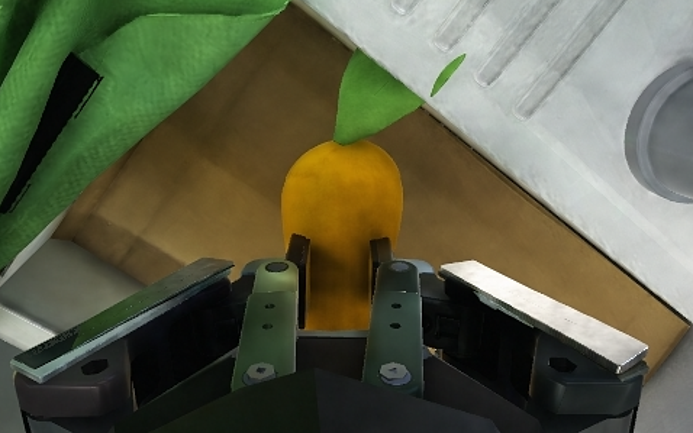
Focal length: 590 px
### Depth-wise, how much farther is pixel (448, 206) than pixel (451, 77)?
About 4.6 inches.

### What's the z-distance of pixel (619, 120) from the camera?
It's roughly 8.1 inches from the lens.

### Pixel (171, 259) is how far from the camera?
11.2 inches.

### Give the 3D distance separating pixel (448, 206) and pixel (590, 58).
That's roughly 5.0 inches.

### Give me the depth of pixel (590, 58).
Its depth is about 7.7 inches.

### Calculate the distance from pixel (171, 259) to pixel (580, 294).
I get 8.9 inches.

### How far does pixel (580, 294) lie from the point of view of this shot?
Roughly 13.3 inches.

